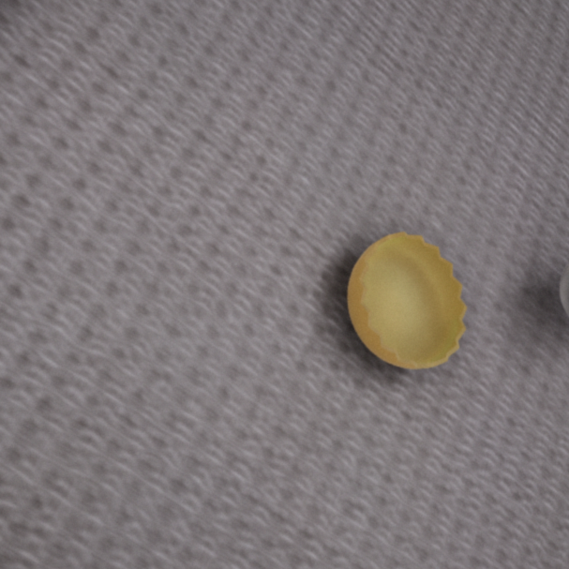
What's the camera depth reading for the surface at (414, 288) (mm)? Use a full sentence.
Relative to the camera, the surface at (414, 288) sits at a depth of 351mm.
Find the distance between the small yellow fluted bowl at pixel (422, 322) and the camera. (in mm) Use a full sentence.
Seen from the camera, the small yellow fluted bowl at pixel (422, 322) lies at a depth of 348mm.
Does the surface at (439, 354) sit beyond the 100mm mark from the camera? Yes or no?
Yes
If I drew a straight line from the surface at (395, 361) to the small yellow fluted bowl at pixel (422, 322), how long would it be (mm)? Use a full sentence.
Going straight from the surface at (395, 361) to the small yellow fluted bowl at pixel (422, 322) covers 32mm.
